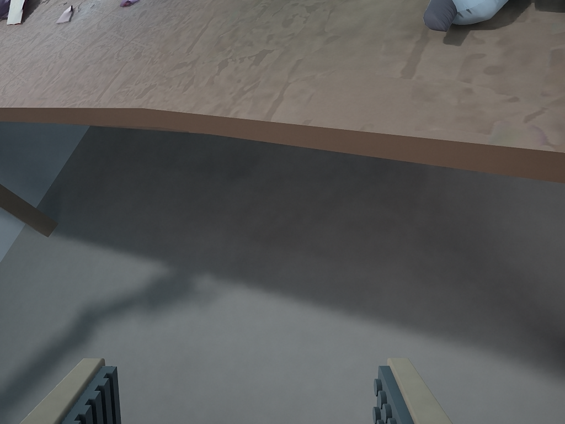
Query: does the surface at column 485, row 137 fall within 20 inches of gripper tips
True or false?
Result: True.
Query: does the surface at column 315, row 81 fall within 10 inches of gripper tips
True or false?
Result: False.
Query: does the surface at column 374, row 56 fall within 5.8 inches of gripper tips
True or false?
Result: False.
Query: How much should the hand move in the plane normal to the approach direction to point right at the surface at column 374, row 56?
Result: 3.2 inches to the right, 4.1 inches up.
